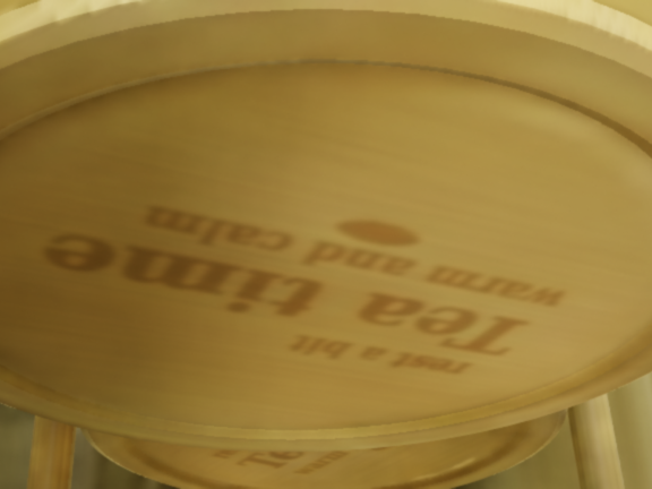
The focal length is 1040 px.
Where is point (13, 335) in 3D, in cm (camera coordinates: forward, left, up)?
(9.2, 2.8, -0.8)

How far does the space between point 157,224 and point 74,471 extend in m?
0.16

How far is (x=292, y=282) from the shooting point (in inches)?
3.33

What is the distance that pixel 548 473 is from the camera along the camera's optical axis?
0.22 metres

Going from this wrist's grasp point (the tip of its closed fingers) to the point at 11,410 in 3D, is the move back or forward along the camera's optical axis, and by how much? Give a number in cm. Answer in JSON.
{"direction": "forward", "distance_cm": 14.3}

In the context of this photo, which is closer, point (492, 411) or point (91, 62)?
point (91, 62)

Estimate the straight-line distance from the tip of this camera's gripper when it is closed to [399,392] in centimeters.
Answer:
1.9

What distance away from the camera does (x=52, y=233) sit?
77 millimetres

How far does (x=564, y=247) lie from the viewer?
81 mm

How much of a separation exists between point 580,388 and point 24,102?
6.5 centimetres

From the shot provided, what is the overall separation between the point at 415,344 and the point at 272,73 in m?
0.04

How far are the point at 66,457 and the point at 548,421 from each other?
73 mm

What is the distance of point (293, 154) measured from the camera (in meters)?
0.07

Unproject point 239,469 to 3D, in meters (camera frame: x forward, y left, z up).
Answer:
(0.179, 0.015, -0.039)

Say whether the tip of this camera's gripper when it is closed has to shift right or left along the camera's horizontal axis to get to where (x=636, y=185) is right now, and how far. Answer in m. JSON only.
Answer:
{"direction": "right", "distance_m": 0.022}

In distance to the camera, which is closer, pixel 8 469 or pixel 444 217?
pixel 444 217

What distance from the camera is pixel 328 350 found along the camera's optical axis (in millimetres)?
96

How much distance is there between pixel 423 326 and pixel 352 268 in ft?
0.04

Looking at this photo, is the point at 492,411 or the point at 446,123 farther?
the point at 492,411

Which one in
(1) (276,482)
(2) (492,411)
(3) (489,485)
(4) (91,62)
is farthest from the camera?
(3) (489,485)

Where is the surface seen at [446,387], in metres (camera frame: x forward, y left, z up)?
(0.105, -0.012, -0.014)

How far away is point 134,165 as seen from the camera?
0.07 m

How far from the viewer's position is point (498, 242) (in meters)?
0.08

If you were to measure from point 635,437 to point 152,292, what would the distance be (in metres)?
0.17

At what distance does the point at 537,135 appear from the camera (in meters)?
0.07

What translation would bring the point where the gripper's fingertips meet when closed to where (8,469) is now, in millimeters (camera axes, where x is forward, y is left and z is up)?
(136, 68, -40)

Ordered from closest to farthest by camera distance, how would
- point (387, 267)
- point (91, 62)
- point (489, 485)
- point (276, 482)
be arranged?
point (91, 62), point (387, 267), point (276, 482), point (489, 485)
